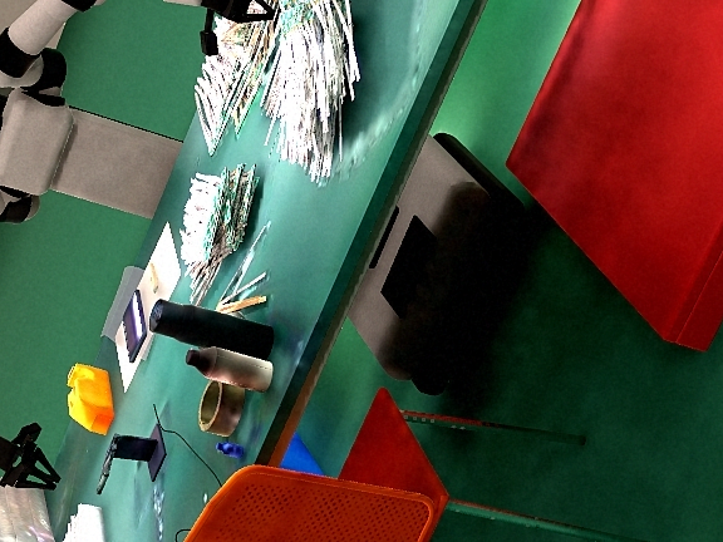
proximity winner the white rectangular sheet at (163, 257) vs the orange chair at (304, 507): orange chair
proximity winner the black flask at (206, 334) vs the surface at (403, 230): black flask at (206, 334)
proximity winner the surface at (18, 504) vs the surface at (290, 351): surface at (290, 351)
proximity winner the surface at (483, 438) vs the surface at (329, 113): surface at (329, 113)
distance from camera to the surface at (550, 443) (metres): 3.9
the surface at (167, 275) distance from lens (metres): 3.8
